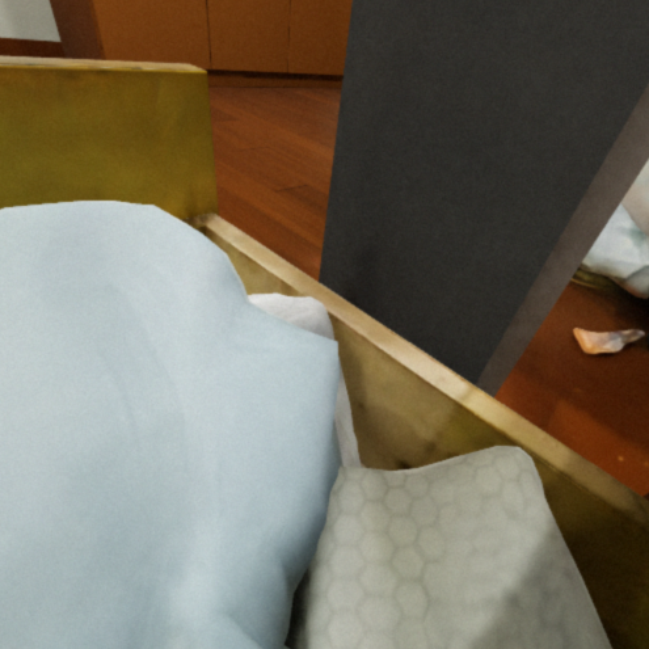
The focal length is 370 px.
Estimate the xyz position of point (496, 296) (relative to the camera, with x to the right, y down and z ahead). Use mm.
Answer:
(89, -14, 183)

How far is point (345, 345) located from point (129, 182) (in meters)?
0.11

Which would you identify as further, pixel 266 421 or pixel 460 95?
pixel 460 95

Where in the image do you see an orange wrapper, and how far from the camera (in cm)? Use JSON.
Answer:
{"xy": [588, 344], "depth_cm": 65.2}

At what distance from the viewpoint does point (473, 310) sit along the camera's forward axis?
0.20 metres

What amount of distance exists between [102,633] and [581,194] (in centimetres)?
18.9

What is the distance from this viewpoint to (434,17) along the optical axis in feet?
0.51

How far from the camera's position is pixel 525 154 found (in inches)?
5.83

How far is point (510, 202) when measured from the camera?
0.525 ft

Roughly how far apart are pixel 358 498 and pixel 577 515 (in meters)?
0.07

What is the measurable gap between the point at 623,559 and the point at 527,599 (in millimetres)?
43

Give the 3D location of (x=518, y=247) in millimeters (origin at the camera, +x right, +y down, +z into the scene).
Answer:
(92, -36, 165)

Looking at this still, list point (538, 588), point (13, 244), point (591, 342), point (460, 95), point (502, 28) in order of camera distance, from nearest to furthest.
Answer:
point (538, 588) < point (13, 244) < point (502, 28) < point (460, 95) < point (591, 342)

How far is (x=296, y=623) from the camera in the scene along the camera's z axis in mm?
95

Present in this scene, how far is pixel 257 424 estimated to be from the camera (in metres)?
0.08

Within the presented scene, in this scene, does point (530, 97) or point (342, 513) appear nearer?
point (342, 513)

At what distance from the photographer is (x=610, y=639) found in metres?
0.11

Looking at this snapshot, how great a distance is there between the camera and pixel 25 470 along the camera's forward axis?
0.228 feet
